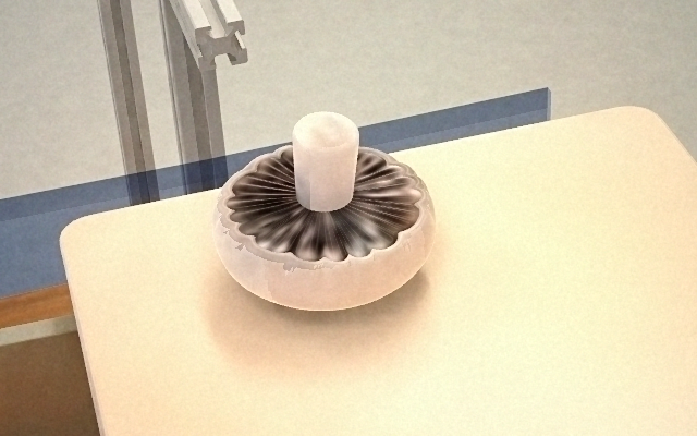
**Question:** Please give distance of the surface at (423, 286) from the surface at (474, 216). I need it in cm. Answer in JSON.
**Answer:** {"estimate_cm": 2.7}

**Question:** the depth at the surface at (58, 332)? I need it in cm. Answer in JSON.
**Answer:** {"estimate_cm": 38.5}

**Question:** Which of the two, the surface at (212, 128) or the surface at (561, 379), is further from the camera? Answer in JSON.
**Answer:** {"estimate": "surface at (212, 128)"}

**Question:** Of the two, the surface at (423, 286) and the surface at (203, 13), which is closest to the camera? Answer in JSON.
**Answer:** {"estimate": "surface at (423, 286)"}

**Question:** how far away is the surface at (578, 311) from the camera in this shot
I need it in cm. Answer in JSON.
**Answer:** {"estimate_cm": 35.6}

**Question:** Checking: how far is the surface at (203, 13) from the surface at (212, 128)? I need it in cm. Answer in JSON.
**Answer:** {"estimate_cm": 12.3}

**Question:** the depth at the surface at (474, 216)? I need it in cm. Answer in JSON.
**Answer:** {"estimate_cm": 38.4}

